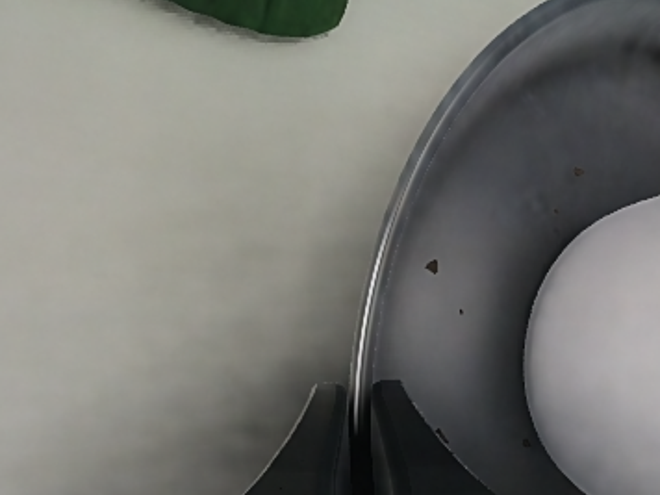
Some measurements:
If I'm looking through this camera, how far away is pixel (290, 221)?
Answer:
182 mm
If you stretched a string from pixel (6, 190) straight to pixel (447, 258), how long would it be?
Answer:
104 mm
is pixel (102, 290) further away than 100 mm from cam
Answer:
yes
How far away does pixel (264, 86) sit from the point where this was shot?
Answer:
177 mm
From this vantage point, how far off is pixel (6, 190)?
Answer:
145 mm
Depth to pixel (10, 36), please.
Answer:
146 mm
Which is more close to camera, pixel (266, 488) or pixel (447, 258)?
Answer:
pixel (266, 488)
